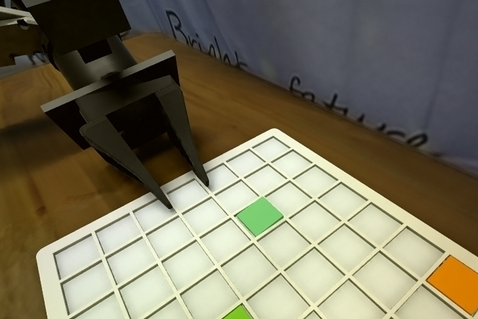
Does a 5 cm opening suffice to grasp the green square tile at pixel (264, 216) across its width? Return a boolean. true
What distance is the green square tile at pixel (264, 216) from the camera at? (Unit: centimetres) ~20.8 cm
